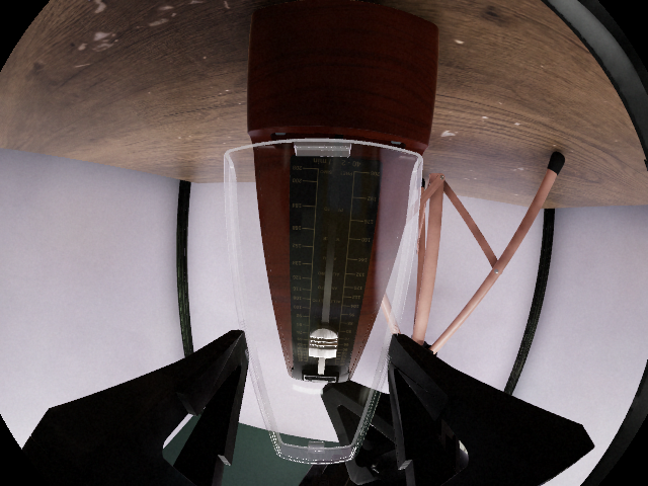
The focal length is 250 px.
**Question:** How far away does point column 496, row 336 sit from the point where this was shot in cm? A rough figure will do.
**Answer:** 66

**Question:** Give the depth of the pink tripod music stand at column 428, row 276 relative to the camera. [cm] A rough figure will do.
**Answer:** 31

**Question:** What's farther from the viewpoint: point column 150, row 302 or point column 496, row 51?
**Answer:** point column 150, row 302

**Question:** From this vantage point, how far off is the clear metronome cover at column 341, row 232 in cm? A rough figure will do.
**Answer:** 8

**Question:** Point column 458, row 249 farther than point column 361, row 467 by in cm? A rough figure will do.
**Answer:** 54

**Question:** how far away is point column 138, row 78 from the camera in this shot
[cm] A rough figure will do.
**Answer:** 12

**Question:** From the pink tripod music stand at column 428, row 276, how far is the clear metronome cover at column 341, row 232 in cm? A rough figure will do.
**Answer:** 28

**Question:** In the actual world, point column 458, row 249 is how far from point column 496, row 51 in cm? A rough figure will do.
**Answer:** 65

